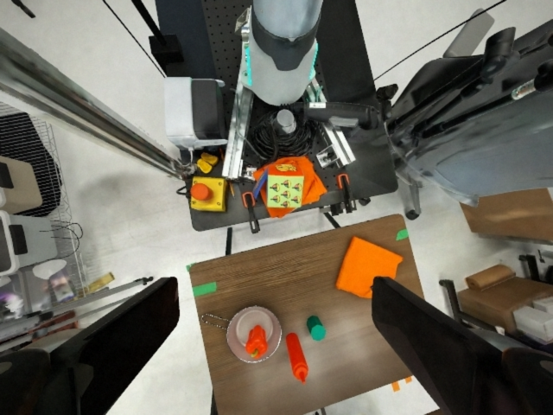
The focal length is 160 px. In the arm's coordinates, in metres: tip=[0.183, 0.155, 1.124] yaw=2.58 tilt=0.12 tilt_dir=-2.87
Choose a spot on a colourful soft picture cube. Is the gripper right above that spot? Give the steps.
Colourful soft picture cube: pixel (280, 196)
Going straight down, the gripper lands at: (263, 222)
Offset right in the picture ≈ 0.030 m
Offset up in the picture ≈ 0.079 m
Picture right, in the arm's axes = (cos(yaw), sin(yaw)) = (cos(2.58), sin(2.58)) = (-0.846, 0.533)
Picture up, in the arm's axes = (-sin(yaw), cos(yaw)) = (-0.533, -0.846)
Move = offset right · picture right + offset up · picture up = 0.030 · (-0.846, 0.533) + 0.079 · (-0.533, -0.846) = (-0.067, -0.051) m
Goal = tip + move = (0.183, 0.155) + (-0.067, -0.051) = (0.116, 0.104) m
Distance to move = √((-0.067)² + (-0.051)²) = 0.084 m
Lined up (within 0.02 m)? 0.084 ≥ 0.02, so no
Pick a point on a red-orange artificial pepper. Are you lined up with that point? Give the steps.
Red-orange artificial pepper: pixel (255, 350)
Going straight down, the gripper lands at: (263, 222)
Offset right in the picture ≈ -0.023 m
Offset up in the picture ≈ -0.267 m
Picture right, in the arm's axes = (cos(yaw), sin(yaw)) = (cos(2.58), sin(2.58)) = (-0.846, 0.533)
Picture up, in the arm's axes = (-sin(yaw), cos(yaw)) = (-0.533, -0.846)
Move = offset right · picture right + offset up · picture up = -0.023 · (-0.846, 0.533) + (-0.267) · (-0.533, -0.846) = (0.162, 0.214) m
Goal = tip + move = (0.183, 0.155) + (0.162, 0.214) = (0.345, 0.369) m
Distance to move = √(0.162² + 0.214²) = 0.268 m
Lined up (within 0.02 m)? 0.268 ≥ 0.02, so no
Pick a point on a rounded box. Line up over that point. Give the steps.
Rounded box: pixel (184, 118)
Going straight down, the gripper lands at: (263, 222)
Offset right in the picture ≈ -0.183 m
Offset up in the picture ≈ 0.256 m
Picture right, in the arm's axes = (cos(yaw), sin(yaw)) = (cos(2.58), sin(2.58)) = (-0.846, 0.533)
Picture up, in the arm's axes = (-sin(yaw), cos(yaw)) = (-0.533, -0.846)
Move = offset right · picture right + offset up · picture up = -0.183 · (-0.846, 0.533) + 0.256 · (-0.533, -0.846) = (0.018, -0.314) m
Goal = tip + move = (0.183, 0.155) + (0.018, -0.314) = (0.201, -0.159) m
Distance to move = √(0.018² + (-0.314)²) = 0.315 m
Lined up to begin with (within 0.02 m)? 0.315 ≥ 0.02, so no
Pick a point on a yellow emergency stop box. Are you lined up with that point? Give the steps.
Yellow emergency stop box: pixel (206, 196)
Going straight down, the gripper lands at: (263, 222)
Offset right in the picture ≈ -0.124 m
Offset up in the picture ≈ 0.078 m
Picture right, in the arm's axes = (cos(yaw), sin(yaw)) = (cos(2.58), sin(2.58)) = (-0.846, 0.533)
Picture up, in the arm's axes = (-sin(yaw), cos(yaw)) = (-0.533, -0.846)
Move = offset right · picture right + offset up · picture up = -0.124 · (-0.846, 0.533) + 0.078 · (-0.533, -0.846) = (0.063, -0.132) m
Goal = tip + move = (0.183, 0.155) + (0.063, -0.132) = (0.246, 0.023) m
Distance to move = √(0.063² + (-0.132)²) = 0.146 m
Lined up (within 0.02 m)? 0.146 ≥ 0.02, so no
